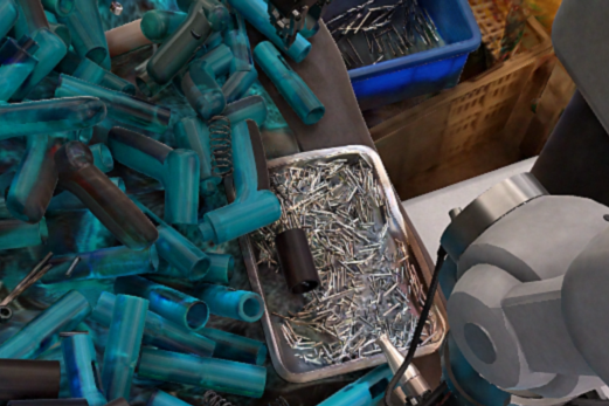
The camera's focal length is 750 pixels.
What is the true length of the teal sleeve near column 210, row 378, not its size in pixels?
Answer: roughly 116 millimeters
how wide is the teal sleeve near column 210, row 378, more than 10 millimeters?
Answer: yep
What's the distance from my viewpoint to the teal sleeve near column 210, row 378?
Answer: roughly 684 millimeters
